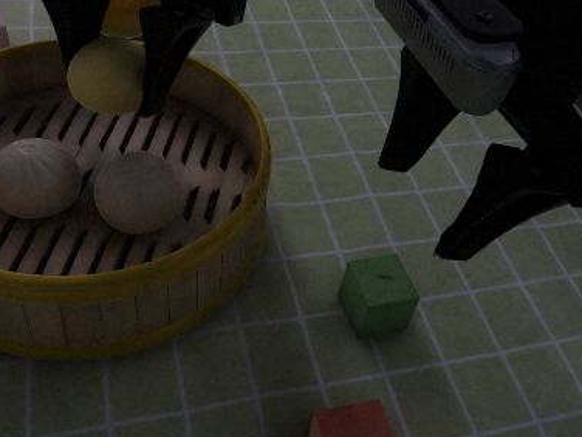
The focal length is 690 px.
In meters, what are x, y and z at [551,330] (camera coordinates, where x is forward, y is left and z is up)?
(0.436, -0.169, -0.073)

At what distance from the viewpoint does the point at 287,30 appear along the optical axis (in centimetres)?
64.5

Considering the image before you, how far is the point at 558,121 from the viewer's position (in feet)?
0.99

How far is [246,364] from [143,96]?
0.577 feet

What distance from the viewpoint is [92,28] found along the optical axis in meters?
0.45

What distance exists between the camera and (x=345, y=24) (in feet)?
2.18

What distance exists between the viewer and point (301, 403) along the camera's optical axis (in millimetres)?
384

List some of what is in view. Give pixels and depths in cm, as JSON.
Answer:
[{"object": "white bun", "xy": [147, 189], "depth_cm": 40.0}, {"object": "green block", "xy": [383, 302], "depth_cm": 39.6}, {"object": "yellow bun", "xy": [109, 61], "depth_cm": 42.2}]

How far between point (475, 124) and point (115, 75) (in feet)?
1.00

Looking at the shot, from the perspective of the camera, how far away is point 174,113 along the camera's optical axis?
0.50m

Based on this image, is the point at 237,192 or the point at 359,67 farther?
the point at 359,67

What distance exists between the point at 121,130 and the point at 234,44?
0.587ft

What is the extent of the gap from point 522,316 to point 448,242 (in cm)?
13.8

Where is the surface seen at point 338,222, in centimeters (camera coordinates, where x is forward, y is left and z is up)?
(48.3, -3.4, -0.3)

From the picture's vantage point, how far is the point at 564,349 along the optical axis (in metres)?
0.43

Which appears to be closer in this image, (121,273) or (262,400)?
(121,273)

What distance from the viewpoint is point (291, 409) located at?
380mm

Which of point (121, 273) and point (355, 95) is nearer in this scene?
point (121, 273)
